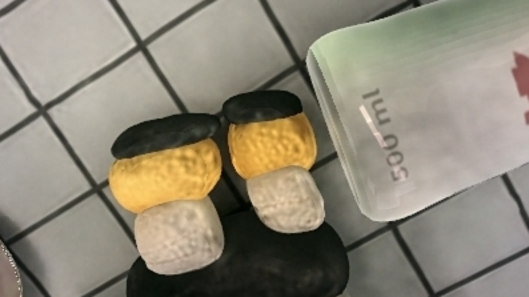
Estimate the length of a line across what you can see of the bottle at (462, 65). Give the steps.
True span ≈ 5.4 cm
Edges: (442, 0), (497, 177)
Apparent span = √((497 - 442)² + (177 - 0)²) = 185 px
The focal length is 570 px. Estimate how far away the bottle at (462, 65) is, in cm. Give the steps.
Distance = focal length · true span / apparent span = 570 · 5.4 / 185 = 16.6 cm
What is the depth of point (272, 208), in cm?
18.1
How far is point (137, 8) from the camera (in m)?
0.203
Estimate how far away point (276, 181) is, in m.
0.180
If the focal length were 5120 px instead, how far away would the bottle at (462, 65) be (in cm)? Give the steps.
Distance = focal length · true span / apparent span = 5120 · 5.4 / 185 = 149.4 cm
